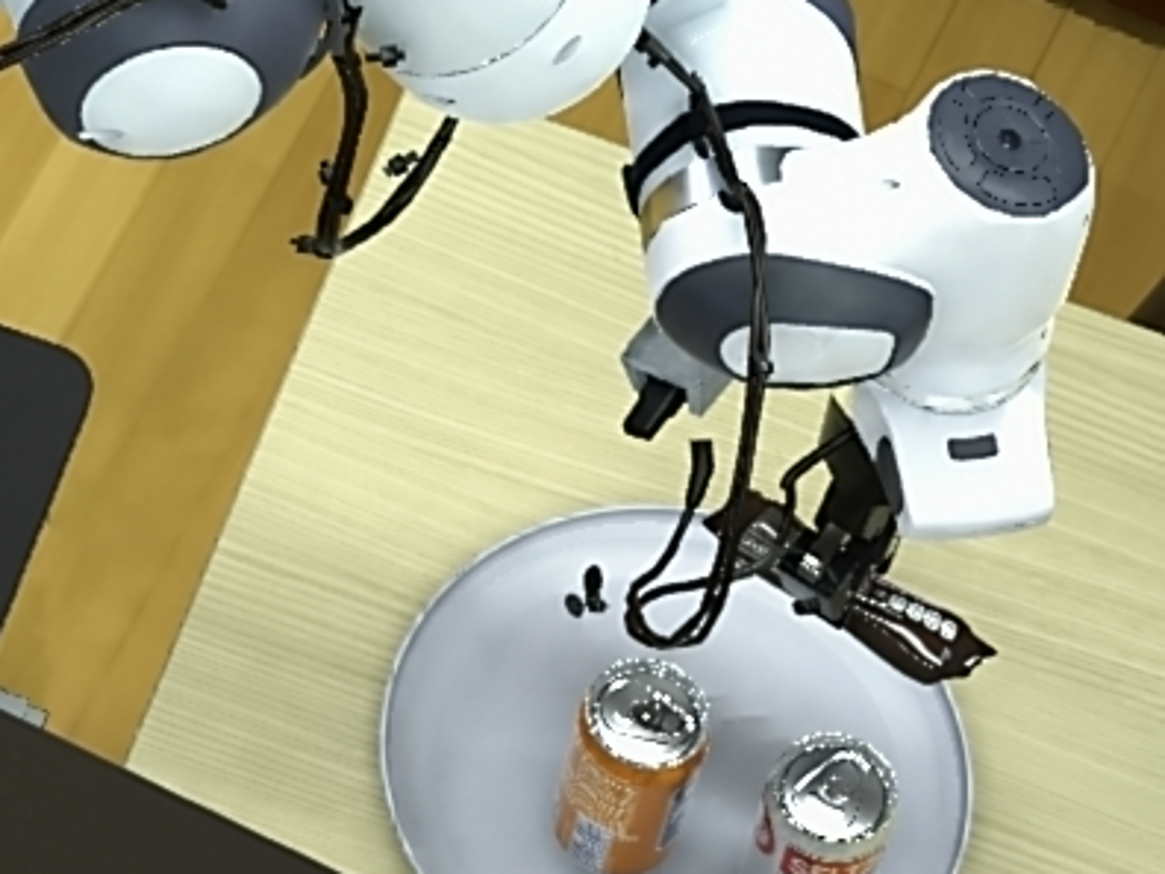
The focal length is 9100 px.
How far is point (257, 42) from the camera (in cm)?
339.9
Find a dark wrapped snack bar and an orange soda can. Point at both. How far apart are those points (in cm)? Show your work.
Dark wrapped snack bar: pixel (901, 625), depth ≈ 393.3 cm
Orange soda can: pixel (636, 722), depth ≈ 394.1 cm
Gap across the image ≈ 12.1 cm
Depth gap = 394.1 − 393.3 = 0.8 cm
Total distance = √(gap across the image² + depth gap²) = √(12.1² + 0.8²) = 12.1 cm
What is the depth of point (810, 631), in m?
4.094
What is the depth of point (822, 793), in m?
3.926
